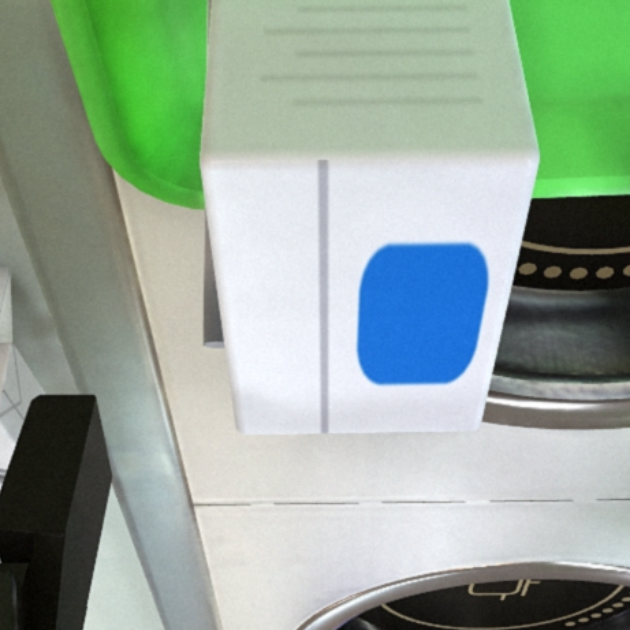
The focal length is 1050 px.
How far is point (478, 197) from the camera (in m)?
0.126
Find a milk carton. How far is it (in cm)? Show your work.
Position in the image: (413, 224)
Endpoints: (204, 217), (527, 217)
Apparent size = 527 - 204 = 323 px
Actual size ~ 4.0 cm
Distance from the camera = focal length * actual size / apparent size = 1050 * 4.0 / 323 = 13.0 cm
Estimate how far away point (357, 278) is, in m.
0.138
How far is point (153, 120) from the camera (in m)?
0.239
